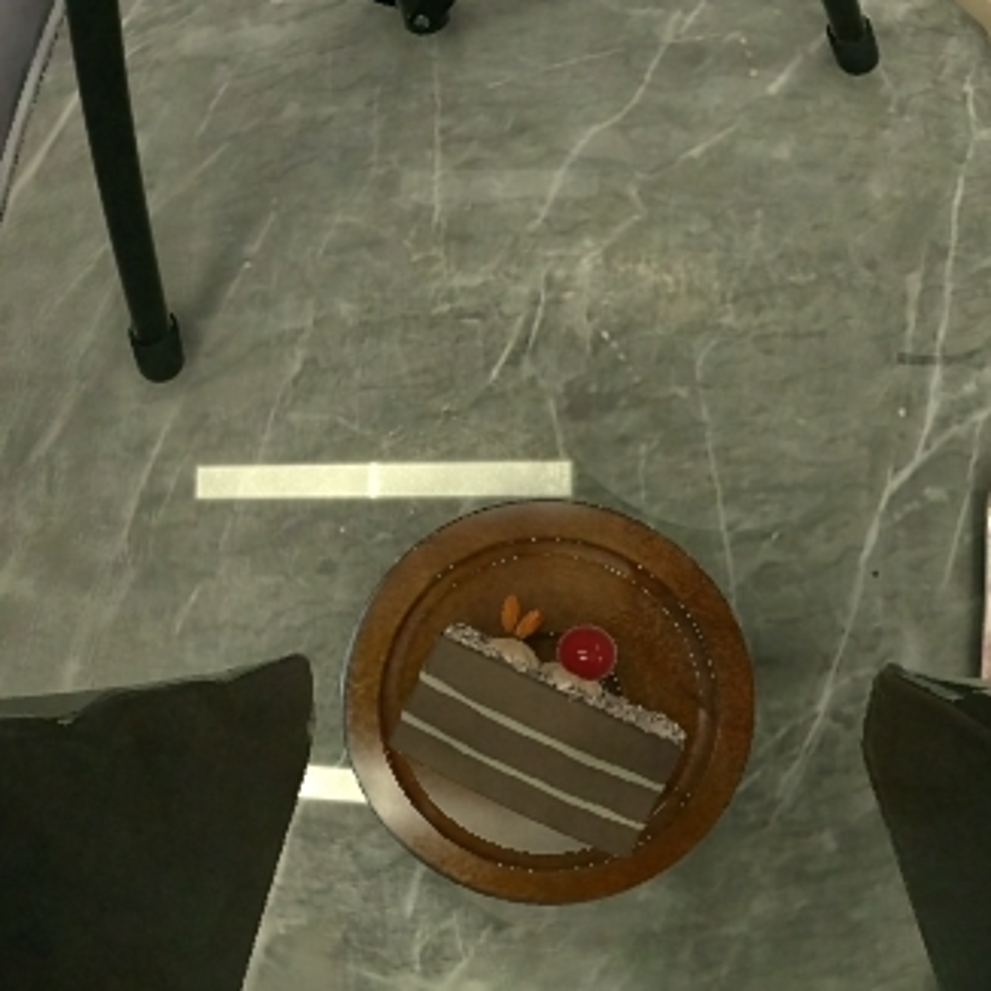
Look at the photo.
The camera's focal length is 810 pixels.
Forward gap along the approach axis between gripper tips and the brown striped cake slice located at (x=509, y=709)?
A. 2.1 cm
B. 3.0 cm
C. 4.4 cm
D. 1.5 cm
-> C
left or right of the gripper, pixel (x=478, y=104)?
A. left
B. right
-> A
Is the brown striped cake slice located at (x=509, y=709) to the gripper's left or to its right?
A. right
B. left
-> B
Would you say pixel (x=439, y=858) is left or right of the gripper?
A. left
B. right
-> A
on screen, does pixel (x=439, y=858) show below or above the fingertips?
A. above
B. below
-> B
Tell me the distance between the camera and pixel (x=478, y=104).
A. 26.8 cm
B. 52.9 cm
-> A
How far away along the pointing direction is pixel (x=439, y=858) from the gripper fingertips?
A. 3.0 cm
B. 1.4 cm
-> A
